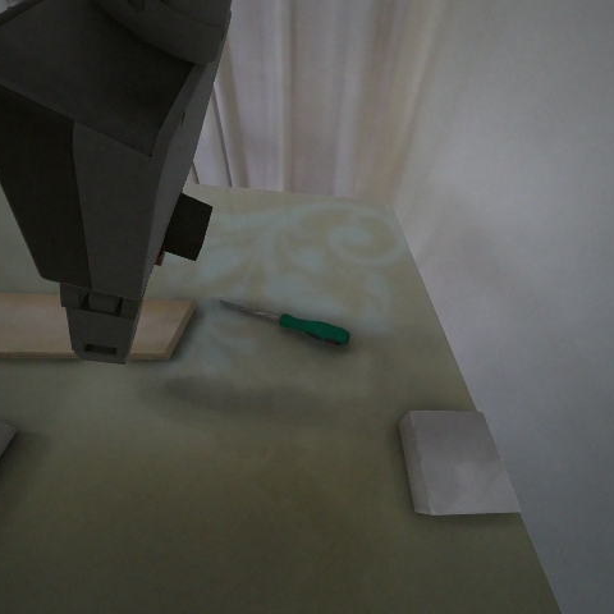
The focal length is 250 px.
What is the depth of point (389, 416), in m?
0.31
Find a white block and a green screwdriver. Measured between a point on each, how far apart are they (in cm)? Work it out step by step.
White block: pixel (445, 480), depth ≈ 23.6 cm
Green screwdriver: pixel (328, 333), depth ≈ 33.8 cm
Offset in the image plane ≈ 16.9 cm
Depth offset = 33.8 - 23.6 = 10.2 cm
Total distance = √(offset in the image plane² + depth offset²) = √(16.9² + 10.2²) = 19.7 cm
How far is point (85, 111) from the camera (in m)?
0.07
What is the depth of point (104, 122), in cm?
7.1
